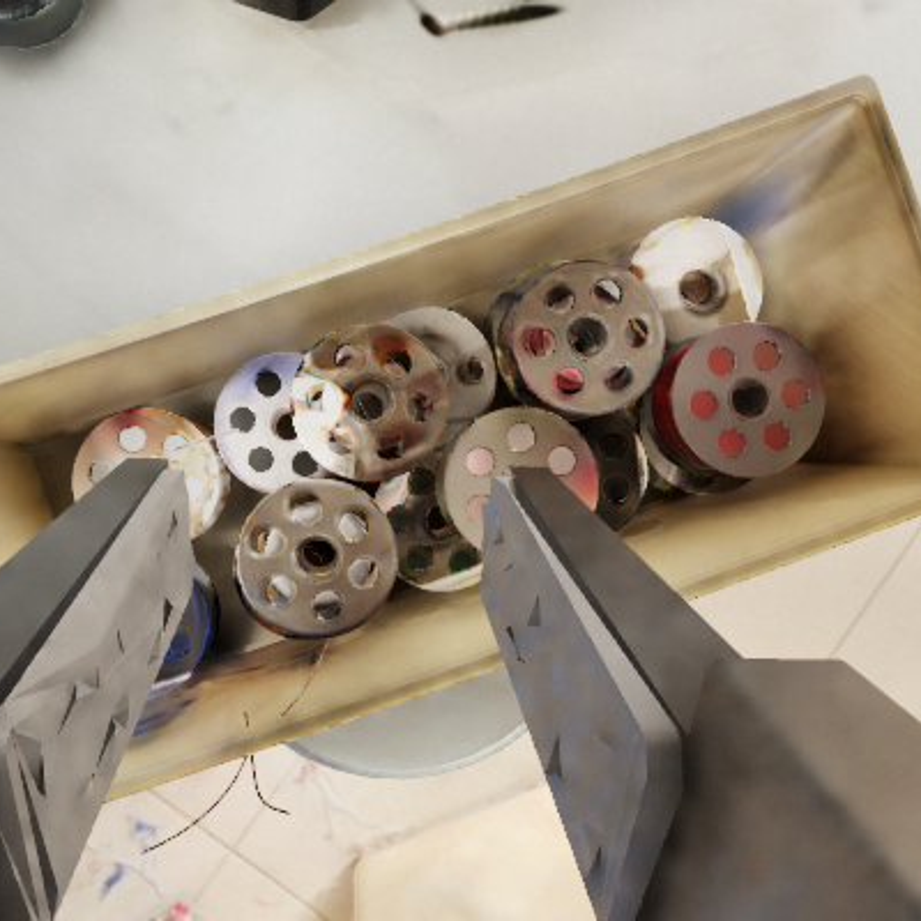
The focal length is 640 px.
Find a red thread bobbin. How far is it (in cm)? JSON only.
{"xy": [703, 415], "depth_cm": 10.8}
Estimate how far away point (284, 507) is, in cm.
10.4
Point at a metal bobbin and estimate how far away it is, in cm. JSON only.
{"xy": [346, 588], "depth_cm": 10.5}
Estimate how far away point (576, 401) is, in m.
0.107
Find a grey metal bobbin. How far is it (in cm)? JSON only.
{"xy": [558, 364], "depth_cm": 10.7}
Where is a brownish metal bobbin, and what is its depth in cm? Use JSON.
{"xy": [369, 376], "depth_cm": 10.5}
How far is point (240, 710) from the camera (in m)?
0.097
